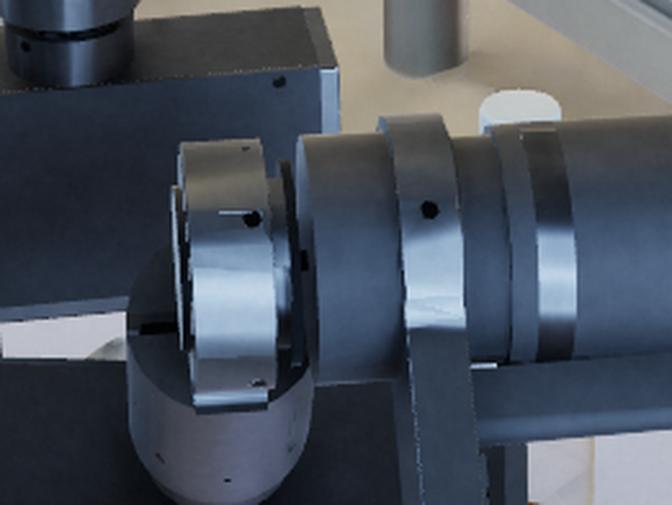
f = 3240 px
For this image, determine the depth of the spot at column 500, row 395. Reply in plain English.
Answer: Relative to the camera, the spot at column 500, row 395 sits at a depth of 72.3 centimetres.
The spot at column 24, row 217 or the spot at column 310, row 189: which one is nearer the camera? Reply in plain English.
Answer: Looking at the spot at column 24, row 217 and the spot at column 310, row 189, the camera sits closer to the spot at column 310, row 189.
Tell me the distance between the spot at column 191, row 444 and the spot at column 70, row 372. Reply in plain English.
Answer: Taking depth into account, the spot at column 191, row 444 and the spot at column 70, row 372 are 8.5 centimetres apart.
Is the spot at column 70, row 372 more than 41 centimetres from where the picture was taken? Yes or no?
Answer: yes
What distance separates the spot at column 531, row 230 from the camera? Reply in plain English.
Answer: From where the picture was taken, the spot at column 531, row 230 is about 71.2 centimetres away.
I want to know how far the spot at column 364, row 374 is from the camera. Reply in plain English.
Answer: The spot at column 364, row 374 sits 72.6 centimetres from the camera.
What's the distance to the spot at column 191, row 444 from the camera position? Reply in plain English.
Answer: The camera sees the spot at column 191, row 444 at a depth of 78.7 centimetres.
